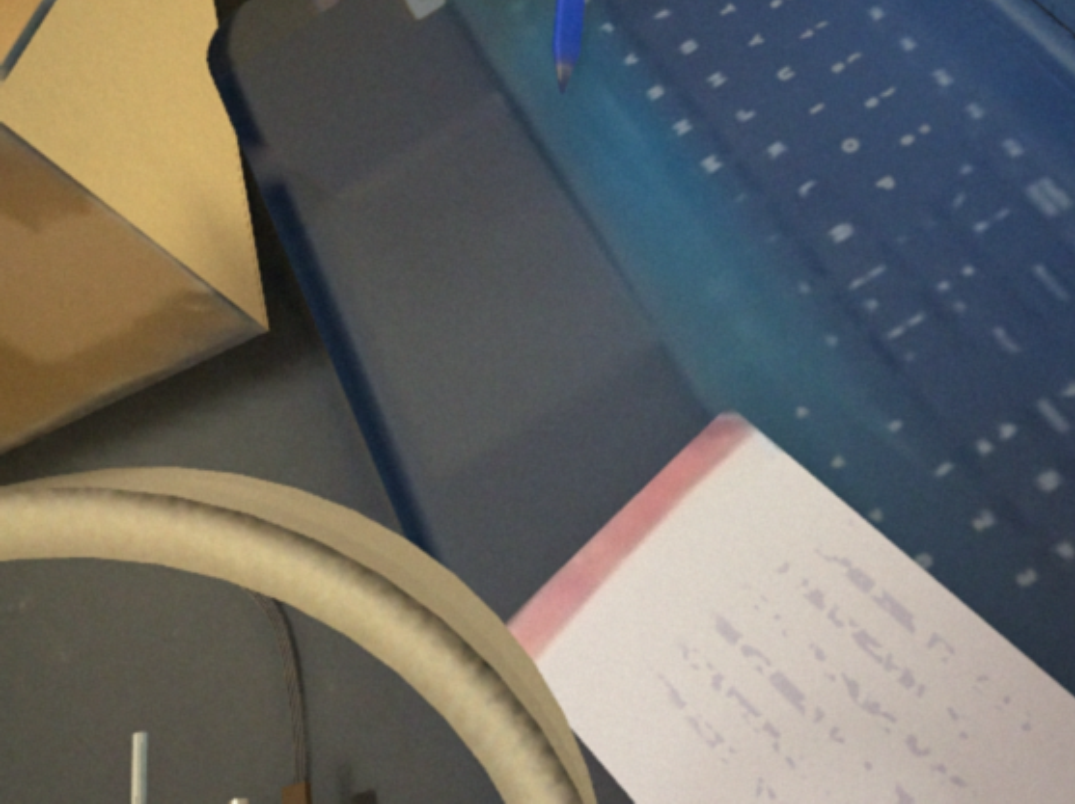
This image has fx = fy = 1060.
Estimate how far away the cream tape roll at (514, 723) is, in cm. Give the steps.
True size: about 4.7 cm
Edges: (54, 476), (569, 723)
Size in the image = sqrt((569 - 54)^2 + (723 - 476)^2) = 571 px
Distance from the camera = focal length * true size / size in the image = 1060 * 4.7 / 571 = 8.7 cm
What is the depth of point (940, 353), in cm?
27.8
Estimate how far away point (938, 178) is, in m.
0.301
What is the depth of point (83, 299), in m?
0.348
